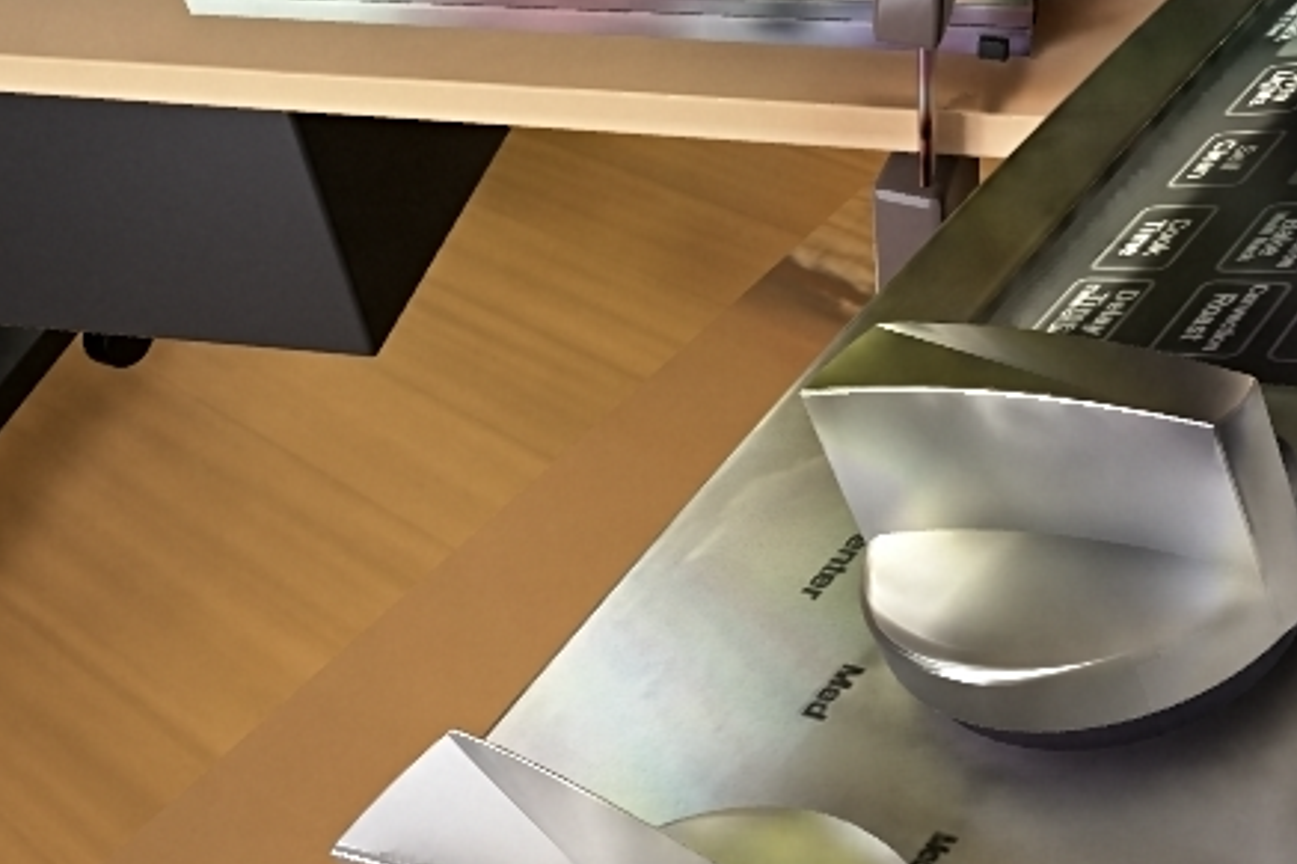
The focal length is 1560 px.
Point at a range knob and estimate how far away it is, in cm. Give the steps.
Location: (1019, 541)
Edge pixels: (860, 575), (1293, 450)
Span in pixels = sqrt((1293 - 860)**2 + (575 - 450)**2) = 451 px
Actual span ~ 5.1 cm
Depth = focal length * actual span / span in pixels = 1560 * 5.1 / 451 = 17.6 cm
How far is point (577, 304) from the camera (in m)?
1.719
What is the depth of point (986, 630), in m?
0.164
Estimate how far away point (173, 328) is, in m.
0.930
